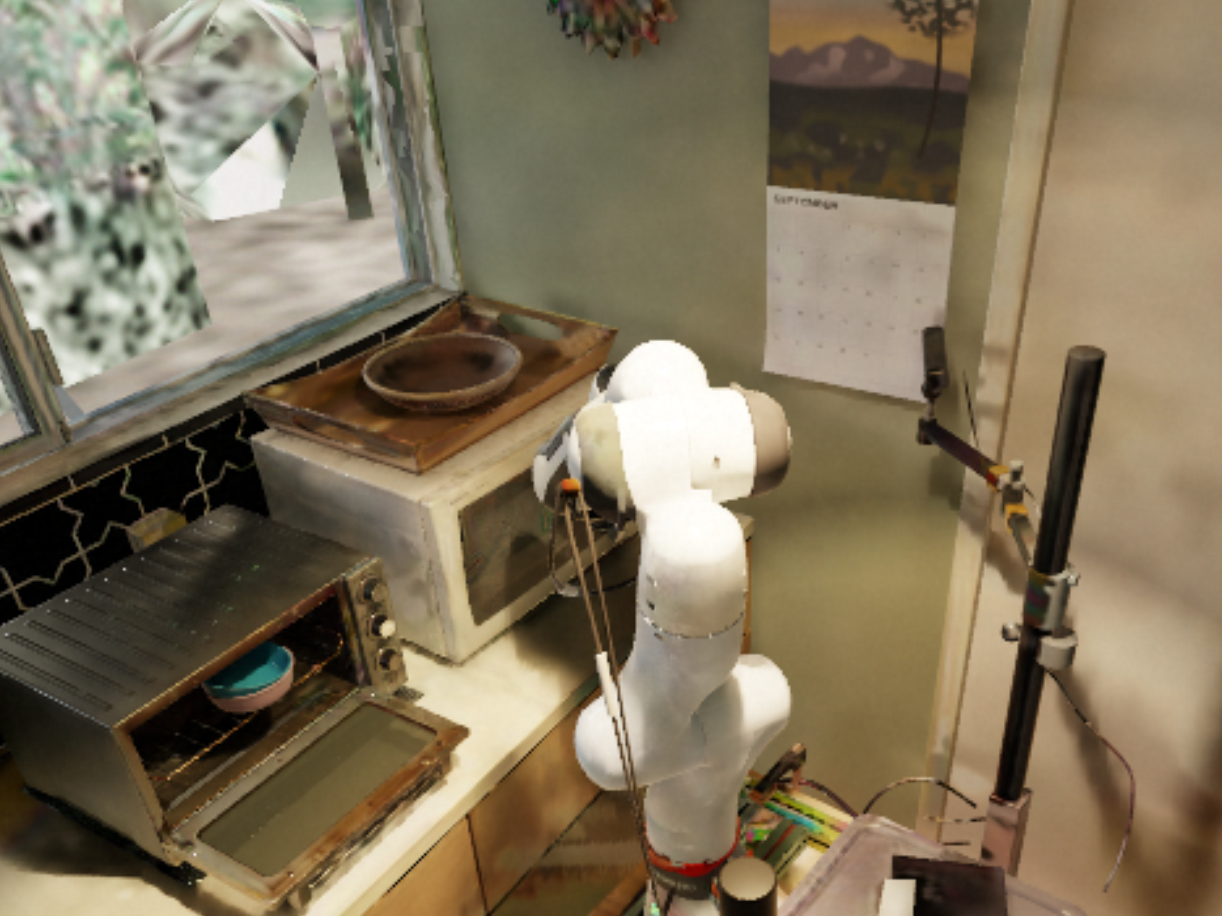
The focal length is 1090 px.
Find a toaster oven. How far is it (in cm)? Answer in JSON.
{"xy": [302, 778], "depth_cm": 141.0}
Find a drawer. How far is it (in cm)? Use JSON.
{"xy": [553, 760], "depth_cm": 166.0}
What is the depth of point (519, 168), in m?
1.921
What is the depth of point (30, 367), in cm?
151.7
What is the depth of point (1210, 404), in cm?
153.2
